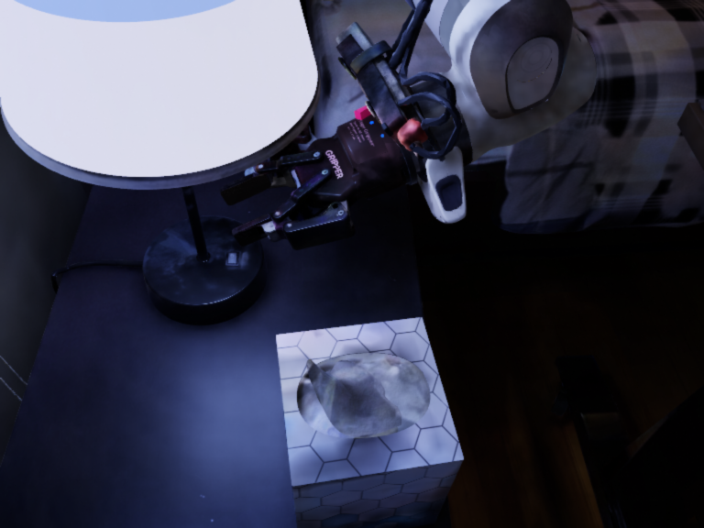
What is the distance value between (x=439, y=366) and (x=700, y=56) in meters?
0.75

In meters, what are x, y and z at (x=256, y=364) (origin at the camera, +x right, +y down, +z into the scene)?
(-0.089, 0.093, 0.581)

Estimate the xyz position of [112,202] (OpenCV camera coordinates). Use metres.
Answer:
(-0.271, -0.070, 0.709)

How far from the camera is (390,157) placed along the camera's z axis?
0.55 m

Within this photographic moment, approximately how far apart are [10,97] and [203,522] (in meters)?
0.34

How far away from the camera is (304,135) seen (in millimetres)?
606

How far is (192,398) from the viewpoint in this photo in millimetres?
557

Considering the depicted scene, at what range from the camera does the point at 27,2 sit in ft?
1.07

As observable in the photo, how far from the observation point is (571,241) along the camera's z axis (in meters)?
1.19

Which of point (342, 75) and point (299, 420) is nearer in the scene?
point (299, 420)

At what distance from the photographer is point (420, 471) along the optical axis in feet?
1.31

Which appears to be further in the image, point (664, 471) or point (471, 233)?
point (471, 233)

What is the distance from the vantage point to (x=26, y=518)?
487mm

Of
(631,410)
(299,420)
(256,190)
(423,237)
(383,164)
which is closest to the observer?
(299,420)

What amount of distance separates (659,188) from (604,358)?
0.46 m

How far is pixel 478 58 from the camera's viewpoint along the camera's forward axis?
1.570 feet

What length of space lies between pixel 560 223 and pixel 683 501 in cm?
47.9
